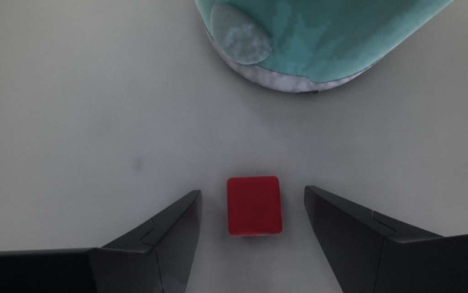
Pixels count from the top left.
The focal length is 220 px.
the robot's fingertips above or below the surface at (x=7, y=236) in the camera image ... Above.
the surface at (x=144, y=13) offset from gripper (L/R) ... Left 0.071 m.
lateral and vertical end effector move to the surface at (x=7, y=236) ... Left 0.136 m; down 0.027 m.
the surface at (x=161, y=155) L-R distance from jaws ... Left 0.053 m.
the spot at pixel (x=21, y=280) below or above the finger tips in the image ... Below.
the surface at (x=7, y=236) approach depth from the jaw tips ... 0.007 m.
